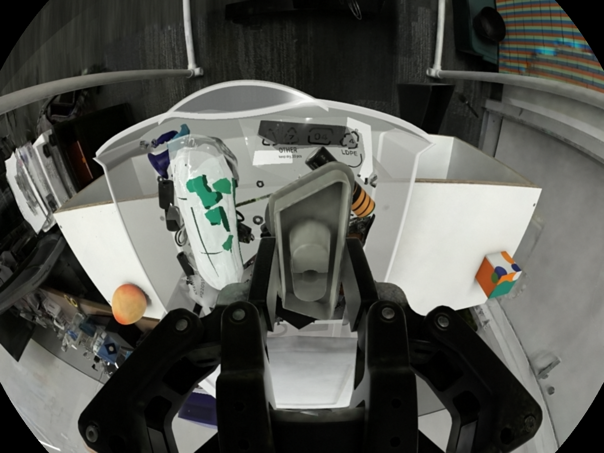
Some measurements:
> closer to camera: the white elongated packet at (205, 232) or the peach at (130, 304)? Reply in plain English.
That's the white elongated packet.
> Depth check: is the multicoloured cube at (494, 281) in front of the surface at (102, 97) from the camera's point of view?
Yes.
> What's the spatial distance between the peach at (130, 304) and the white elongated packet at (205, 232)? (Unit: inches) Reply in plain English.
Close to 14.8 inches.
> Can you tell me which is farther away, the surface at (69, 112) or the surface at (196, 371)? Reply in plain English.
It's the surface at (69, 112).
> The surface at (177, 86): more than 10 inches from the lens or not?
Yes.
